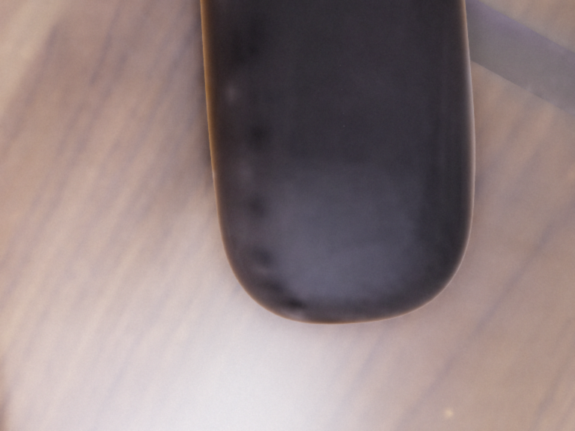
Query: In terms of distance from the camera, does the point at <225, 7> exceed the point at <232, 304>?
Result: No.
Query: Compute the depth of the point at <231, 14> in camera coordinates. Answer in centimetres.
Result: About 15.2 cm from the camera.
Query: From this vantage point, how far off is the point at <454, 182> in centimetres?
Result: Roughly 14.7 cm.
